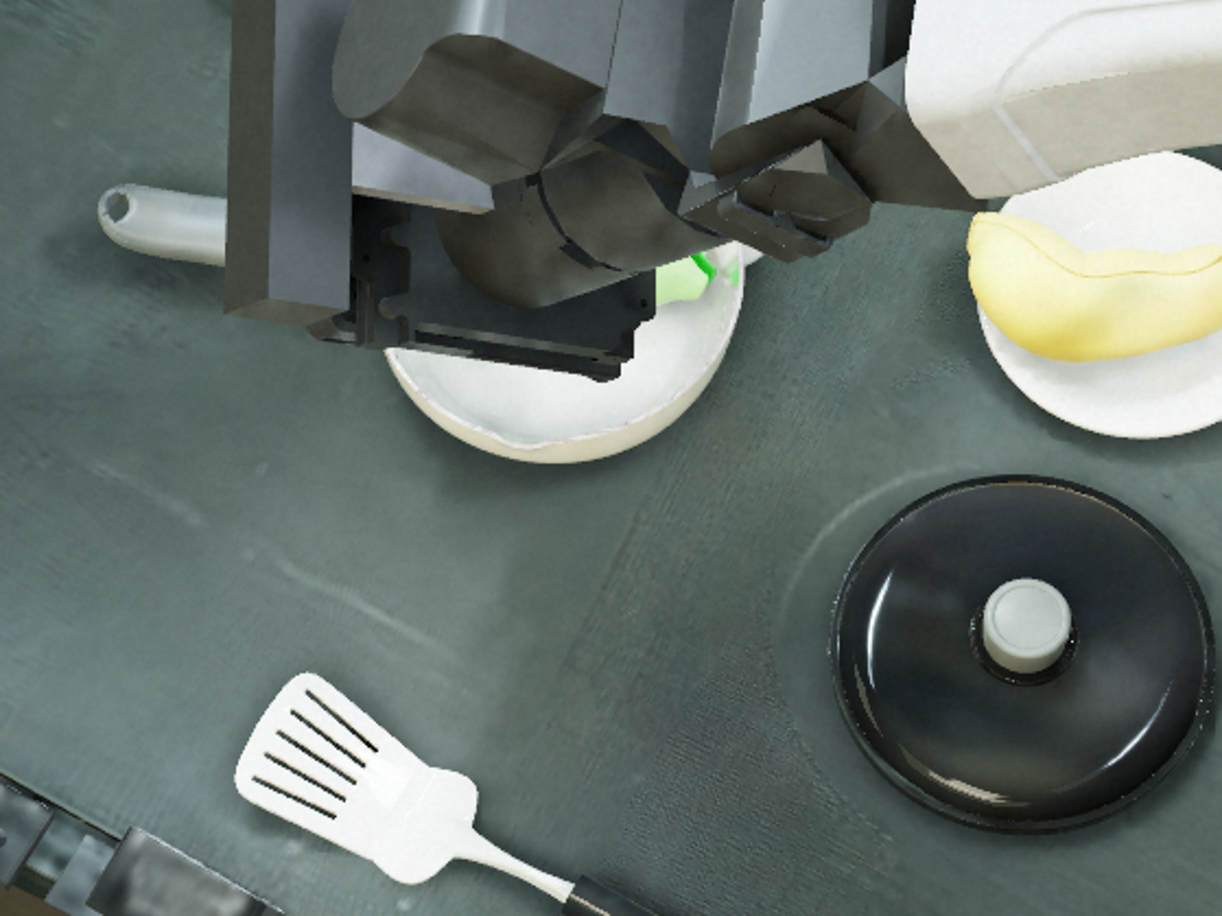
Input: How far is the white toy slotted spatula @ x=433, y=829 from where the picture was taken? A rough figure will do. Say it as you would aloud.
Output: six feet
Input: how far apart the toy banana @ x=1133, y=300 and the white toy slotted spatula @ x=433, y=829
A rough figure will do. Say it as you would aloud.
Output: one foot
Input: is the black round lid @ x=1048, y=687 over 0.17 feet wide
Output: yes
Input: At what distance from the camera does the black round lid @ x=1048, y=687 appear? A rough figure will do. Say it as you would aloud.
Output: six feet
